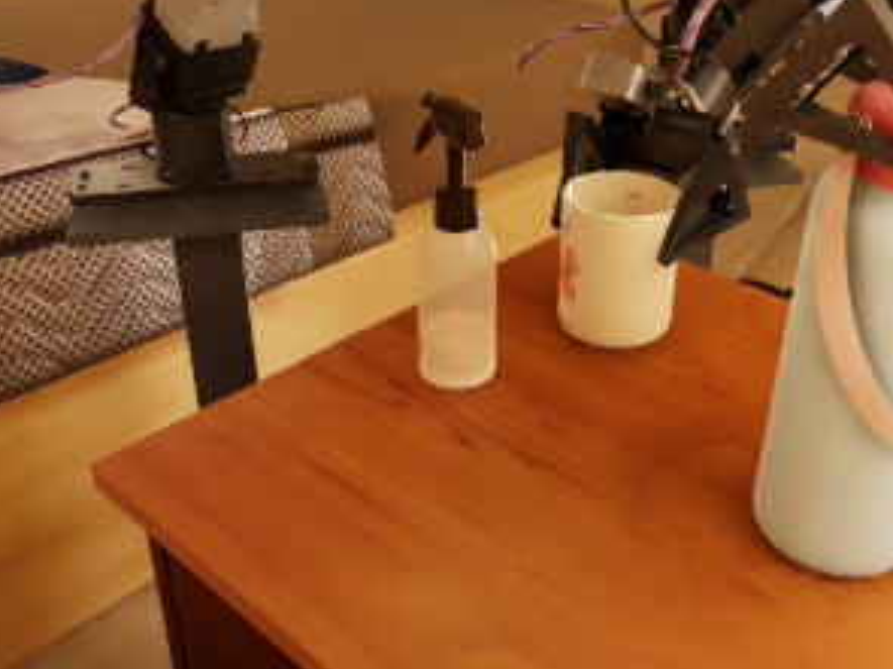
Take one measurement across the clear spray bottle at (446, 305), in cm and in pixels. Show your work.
Actual span ≈ 4.8 cm
Opposite edges: (418, 305), (496, 305)
Span in the image = 496 - 418 = 78 px
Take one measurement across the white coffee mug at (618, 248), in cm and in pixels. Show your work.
Actual span ≈ 12.5 cm
Opposite edges: (614, 347), (622, 173)
Span in the image = sqrt((622 - 614)^2 + (347 - 173)^2) = 174 px
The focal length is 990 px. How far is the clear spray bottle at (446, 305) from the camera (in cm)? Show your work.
Distance from the camera = focal length * actual span / span in the image = 990 * 4.8 / 78 = 60.9 cm
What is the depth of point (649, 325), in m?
0.68
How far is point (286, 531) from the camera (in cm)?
51.3
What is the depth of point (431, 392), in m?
0.63
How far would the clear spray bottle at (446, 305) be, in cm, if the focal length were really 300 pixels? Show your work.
Distance from the camera = focal length * actual span / span in the image = 300 * 4.8 / 78 = 18.5 cm
